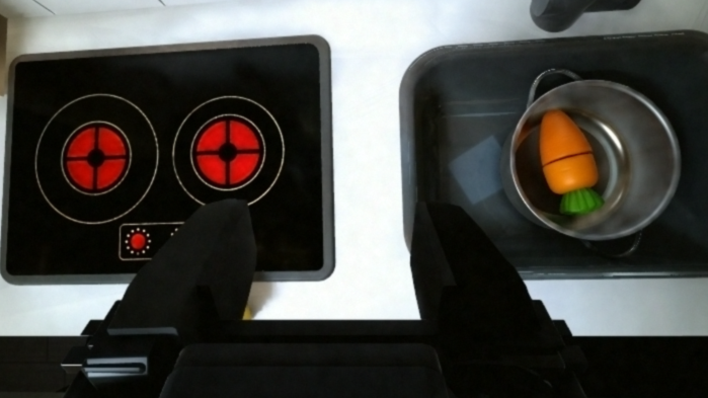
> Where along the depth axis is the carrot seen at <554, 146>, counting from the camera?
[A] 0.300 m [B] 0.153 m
[A]
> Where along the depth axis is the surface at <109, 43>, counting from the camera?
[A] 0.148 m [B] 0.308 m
[B]
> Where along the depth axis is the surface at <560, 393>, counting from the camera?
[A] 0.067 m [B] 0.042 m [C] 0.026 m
[A]
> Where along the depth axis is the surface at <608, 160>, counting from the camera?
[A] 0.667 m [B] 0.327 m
[B]
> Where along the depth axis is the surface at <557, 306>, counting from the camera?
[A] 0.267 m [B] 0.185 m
[A]
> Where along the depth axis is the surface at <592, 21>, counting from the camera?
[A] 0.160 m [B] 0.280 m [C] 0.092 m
[B]
